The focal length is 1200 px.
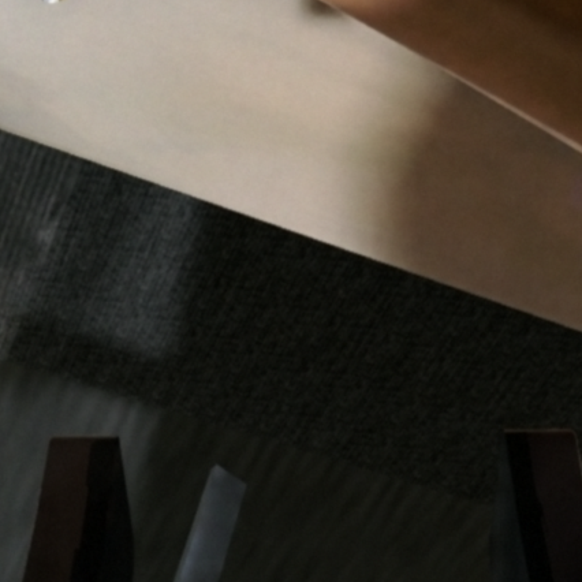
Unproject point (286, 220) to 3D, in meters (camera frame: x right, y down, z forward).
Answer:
(-0.001, -0.013, 0.225)

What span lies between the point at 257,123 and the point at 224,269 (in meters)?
0.998

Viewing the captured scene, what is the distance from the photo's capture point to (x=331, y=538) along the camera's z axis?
4.824 feet

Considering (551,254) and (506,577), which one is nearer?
(506,577)

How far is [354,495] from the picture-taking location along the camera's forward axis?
4.660 ft

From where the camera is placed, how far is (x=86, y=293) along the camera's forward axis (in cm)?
122.7

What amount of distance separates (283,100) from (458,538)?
51.99 inches

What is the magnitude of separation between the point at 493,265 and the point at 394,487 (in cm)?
120.5

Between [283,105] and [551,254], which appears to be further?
[551,254]

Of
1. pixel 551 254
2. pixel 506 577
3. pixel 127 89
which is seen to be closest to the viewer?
pixel 506 577

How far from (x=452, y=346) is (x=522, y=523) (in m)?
1.162

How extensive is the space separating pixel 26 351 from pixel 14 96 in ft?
3.608

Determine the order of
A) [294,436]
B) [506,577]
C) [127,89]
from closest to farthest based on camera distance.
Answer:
[506,577] → [127,89] → [294,436]

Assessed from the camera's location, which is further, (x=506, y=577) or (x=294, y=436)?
(x=294, y=436)

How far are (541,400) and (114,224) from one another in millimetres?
509

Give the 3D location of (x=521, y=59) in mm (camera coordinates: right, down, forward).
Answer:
(26, -26, 132)

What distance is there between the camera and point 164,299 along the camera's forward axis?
123.3 cm

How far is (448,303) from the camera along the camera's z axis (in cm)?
123.4

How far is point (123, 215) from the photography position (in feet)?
3.823

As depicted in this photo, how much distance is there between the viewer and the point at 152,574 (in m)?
1.515

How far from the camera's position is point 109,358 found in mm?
1284

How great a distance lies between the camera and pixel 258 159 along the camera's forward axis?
21.7cm

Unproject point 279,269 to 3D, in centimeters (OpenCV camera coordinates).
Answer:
(-1.2, -2.1, 120.7)
